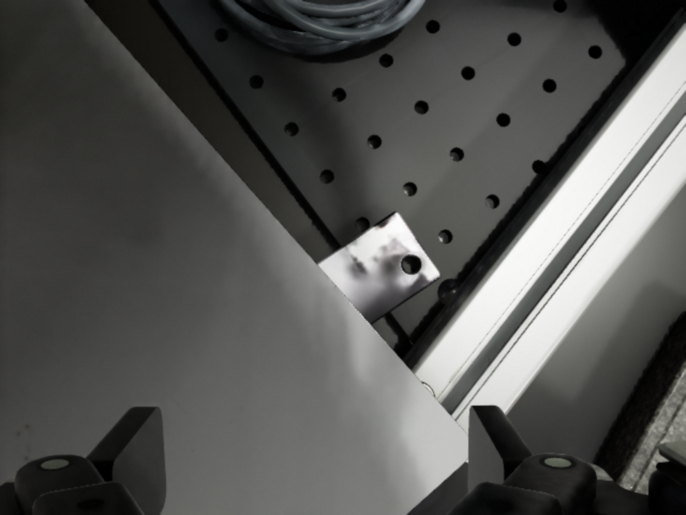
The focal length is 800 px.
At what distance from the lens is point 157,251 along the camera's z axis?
11.56 inches

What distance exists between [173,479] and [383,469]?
76 millimetres

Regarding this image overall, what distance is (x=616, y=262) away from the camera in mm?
303

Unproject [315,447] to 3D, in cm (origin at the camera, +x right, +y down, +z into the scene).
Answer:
(-1.0, 6.9, 29.2)

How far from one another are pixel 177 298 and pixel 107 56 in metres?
0.093

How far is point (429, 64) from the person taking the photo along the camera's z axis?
0.348 metres

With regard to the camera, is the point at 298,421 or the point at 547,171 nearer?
the point at 298,421

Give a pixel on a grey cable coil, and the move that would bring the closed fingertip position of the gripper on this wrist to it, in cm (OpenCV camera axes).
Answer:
(325, 37), offset (-0.1, -12.8, 14.2)

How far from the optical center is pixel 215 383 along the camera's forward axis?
29.2 centimetres

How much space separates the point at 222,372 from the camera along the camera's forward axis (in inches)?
11.51

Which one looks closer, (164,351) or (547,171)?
(164,351)

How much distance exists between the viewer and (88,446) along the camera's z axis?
0.291 metres

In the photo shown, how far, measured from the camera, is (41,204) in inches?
11.57

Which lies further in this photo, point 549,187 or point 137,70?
point 549,187

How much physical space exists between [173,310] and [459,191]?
0.132 metres

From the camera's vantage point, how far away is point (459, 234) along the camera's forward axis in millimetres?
344

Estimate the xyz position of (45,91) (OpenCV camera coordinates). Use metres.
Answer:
(-0.109, -0.061, 0.295)

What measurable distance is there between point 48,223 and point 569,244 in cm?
19.5
